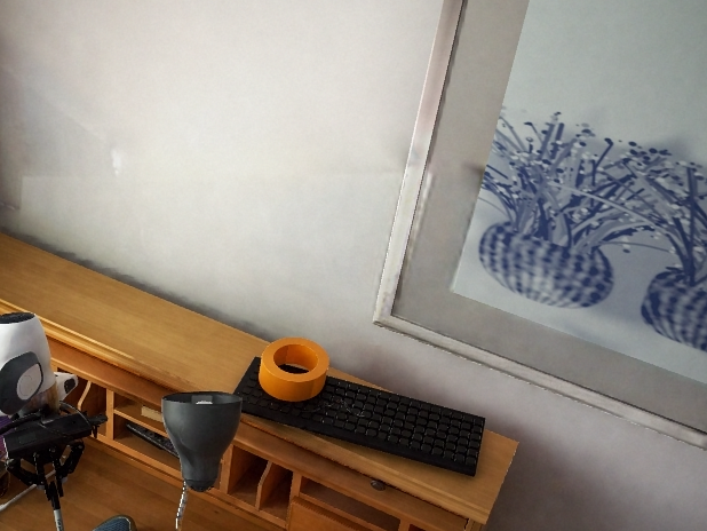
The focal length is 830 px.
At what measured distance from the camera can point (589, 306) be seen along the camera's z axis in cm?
134.0

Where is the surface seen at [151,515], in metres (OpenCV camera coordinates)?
(-0.422, 0.522, 1.733)

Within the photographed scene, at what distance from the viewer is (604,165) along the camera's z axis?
1239mm

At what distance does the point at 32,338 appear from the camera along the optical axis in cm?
132.7

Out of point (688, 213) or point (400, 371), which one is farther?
point (400, 371)

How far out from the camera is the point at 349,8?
131.3 cm

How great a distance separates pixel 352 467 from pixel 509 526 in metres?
0.415

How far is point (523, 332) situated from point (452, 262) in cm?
16.9

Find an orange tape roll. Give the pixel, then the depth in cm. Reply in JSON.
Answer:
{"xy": [317, 358], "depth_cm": 146.7}

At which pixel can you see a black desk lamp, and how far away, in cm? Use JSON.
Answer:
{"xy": [191, 414], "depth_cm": 125.9}

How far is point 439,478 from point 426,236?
40.2 centimetres

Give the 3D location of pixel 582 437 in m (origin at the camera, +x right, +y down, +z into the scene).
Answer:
(0.401, 0.301, 1.456)

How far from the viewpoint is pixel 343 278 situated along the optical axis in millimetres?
1526

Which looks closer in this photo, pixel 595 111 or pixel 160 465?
pixel 595 111

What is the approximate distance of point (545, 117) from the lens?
1.247 metres

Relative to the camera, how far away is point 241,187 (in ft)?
5.042

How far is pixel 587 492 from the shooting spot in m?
1.498

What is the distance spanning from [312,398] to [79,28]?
80.9 cm

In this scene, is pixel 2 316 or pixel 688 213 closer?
pixel 688 213

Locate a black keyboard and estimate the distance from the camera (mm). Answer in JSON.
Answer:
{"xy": [459, 432], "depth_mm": 1434}
